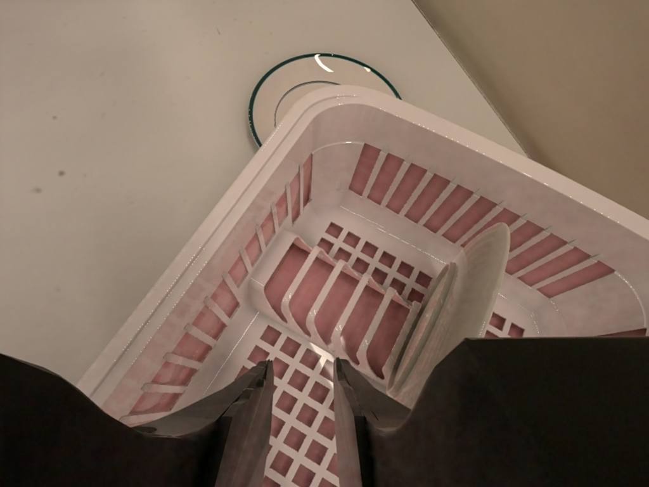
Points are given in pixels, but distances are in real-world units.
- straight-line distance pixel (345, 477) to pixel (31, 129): 18.4 in
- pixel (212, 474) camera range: 2.7 in
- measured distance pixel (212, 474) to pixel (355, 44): 20.6 in
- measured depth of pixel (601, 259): 11.1 in
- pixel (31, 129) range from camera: 15.5 in
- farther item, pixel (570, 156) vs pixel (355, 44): Pixel (355, 44)
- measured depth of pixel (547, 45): 15.9 in
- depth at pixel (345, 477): 3.7 in
